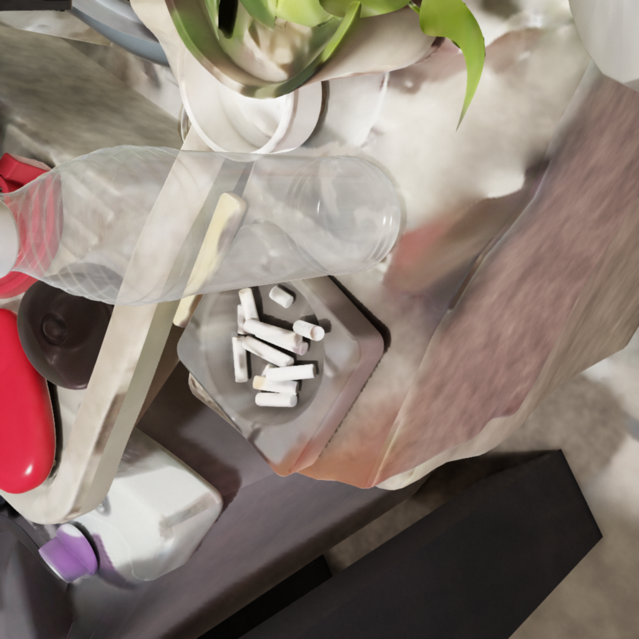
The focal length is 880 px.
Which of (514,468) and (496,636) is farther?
(514,468)

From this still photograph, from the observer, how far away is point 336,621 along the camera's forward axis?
80.9 cm

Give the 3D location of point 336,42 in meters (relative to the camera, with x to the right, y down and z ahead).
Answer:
(0.006, -0.099, 0.312)

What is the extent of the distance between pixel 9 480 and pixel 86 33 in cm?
46.1

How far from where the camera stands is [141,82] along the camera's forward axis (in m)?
0.847

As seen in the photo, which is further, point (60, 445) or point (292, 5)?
point (60, 445)

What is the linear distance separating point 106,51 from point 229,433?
0.398 metres

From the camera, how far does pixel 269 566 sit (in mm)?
1020

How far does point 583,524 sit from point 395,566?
0.464m

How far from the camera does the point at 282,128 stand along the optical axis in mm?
410

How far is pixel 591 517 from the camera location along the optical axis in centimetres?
129.0

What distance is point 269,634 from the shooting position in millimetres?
840

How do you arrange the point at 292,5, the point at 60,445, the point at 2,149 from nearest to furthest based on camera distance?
the point at 292,5 → the point at 60,445 → the point at 2,149

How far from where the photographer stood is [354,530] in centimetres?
127.2

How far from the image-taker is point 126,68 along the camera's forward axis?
857mm

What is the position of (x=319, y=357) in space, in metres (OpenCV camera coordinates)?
(0.000, 0.021, 0.469)

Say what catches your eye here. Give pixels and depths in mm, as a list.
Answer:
- cigarette butt (259, 383): 473 mm
- clear plastic bottle (239, 221): 324 mm

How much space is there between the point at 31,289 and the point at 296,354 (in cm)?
21.4
